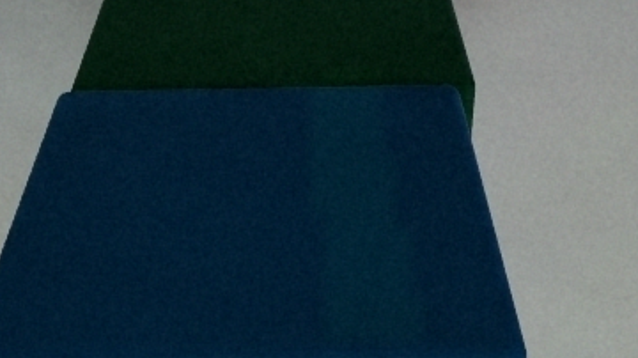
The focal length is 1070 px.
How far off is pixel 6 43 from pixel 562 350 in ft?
0.532

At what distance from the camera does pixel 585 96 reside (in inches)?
9.67

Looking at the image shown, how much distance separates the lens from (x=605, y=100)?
0.807 feet

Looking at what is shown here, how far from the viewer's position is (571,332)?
0.284 metres

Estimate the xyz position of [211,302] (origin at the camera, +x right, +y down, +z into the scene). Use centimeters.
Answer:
(-1.0, 1.1, 9.5)

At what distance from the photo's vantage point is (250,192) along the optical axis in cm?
11.1

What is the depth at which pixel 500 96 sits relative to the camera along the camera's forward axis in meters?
0.245

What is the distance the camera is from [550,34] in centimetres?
23.7

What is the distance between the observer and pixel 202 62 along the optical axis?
0.137 metres

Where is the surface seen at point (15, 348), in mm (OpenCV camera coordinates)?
(-26, 14, 90)

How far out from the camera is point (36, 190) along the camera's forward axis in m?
0.111

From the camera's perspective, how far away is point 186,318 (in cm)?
9.4

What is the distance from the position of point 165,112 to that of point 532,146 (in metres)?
0.144

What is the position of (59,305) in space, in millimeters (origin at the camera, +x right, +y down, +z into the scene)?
(-23, 11, 95)

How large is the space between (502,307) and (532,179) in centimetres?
16.7

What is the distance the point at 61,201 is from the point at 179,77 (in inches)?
1.17
